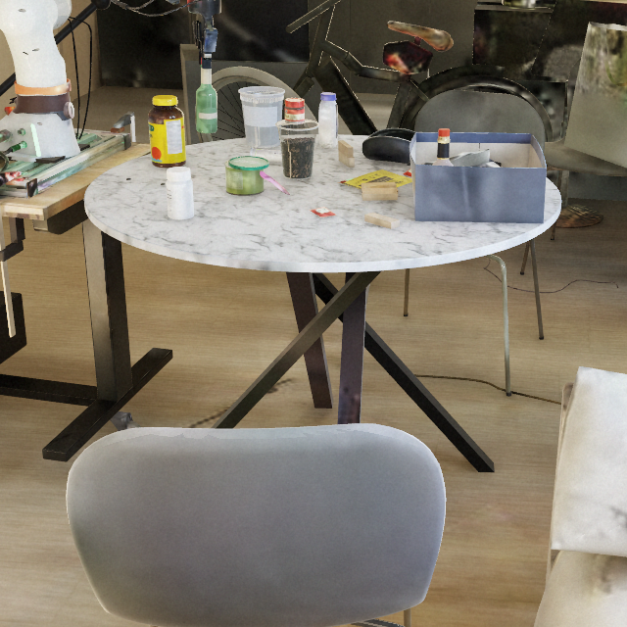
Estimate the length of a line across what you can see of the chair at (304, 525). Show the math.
Physical size ≈ 46.3 cm
Edges: (69, 525), (443, 525)
Apparent size = 443 - 69 = 374 px
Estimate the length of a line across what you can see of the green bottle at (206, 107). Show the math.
Physical size ≈ 14.9 cm
Edges: (206, 69), (206, 132)
Apparent size = 132 - 69 = 63 px
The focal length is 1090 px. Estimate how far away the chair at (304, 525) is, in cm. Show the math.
Distance = focal length × physical size / apparent size = 1090 × 46.3 / 374 = 134.9 cm
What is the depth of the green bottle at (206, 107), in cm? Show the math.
Distance = focal length × physical size / apparent size = 1090 × 14.9 / 63 = 257.8 cm
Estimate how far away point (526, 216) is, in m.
2.229
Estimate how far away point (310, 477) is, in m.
1.298
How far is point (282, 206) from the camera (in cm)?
229.2
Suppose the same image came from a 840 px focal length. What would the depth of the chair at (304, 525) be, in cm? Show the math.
Distance = focal length × physical size / apparent size = 840 × 46.3 / 374 = 104.0 cm
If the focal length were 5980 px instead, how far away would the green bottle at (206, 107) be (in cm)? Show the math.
Distance = focal length × physical size / apparent size = 5980 × 14.9 / 63 = 1414.3 cm
